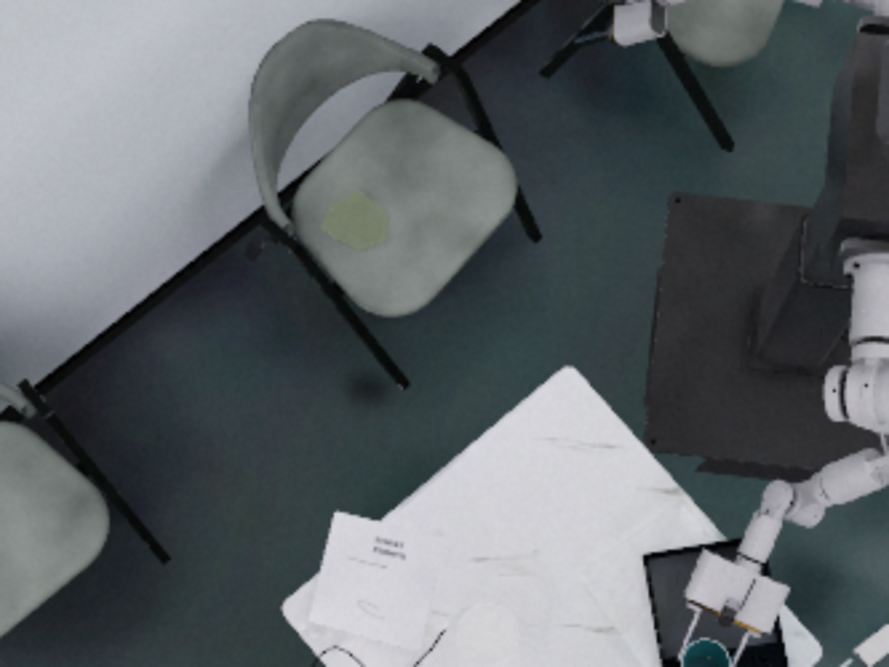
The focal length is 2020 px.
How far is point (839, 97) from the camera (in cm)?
323.9
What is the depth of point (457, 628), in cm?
326.5
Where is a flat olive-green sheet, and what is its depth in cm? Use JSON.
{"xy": [359, 233], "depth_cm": 414.3}
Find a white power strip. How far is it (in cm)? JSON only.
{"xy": [876, 644], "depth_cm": 435.7}
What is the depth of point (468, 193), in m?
4.181
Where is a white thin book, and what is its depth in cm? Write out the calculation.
Position in the image: (396, 585)
Endpoints: (320, 567), (432, 595)
Size in the image = √((432 - 320)² + (595 - 567)²) = 115 px
True size ≈ 20.8 cm
Distance from the camera = focal length × true size / size in the image = 2020 × 20.8 / 115 = 365.4 cm
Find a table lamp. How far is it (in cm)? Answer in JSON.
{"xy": [492, 660], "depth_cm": 325.8}
